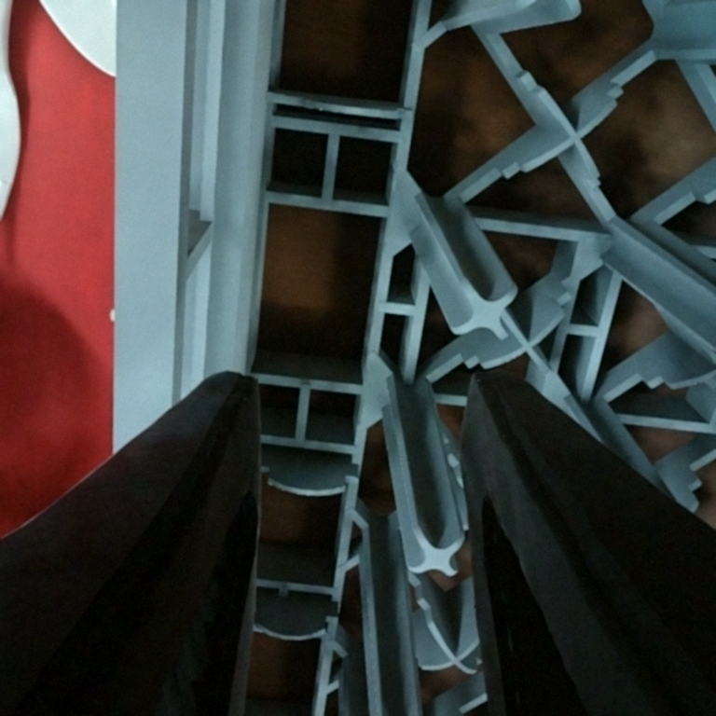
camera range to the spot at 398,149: 7.7 inches
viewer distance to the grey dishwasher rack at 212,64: 5.7 inches
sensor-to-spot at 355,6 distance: 7.9 inches
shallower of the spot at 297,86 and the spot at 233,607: the spot at 233,607
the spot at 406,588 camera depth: 8.4 inches
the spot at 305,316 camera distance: 9.1 inches
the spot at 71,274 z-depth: 8.7 inches
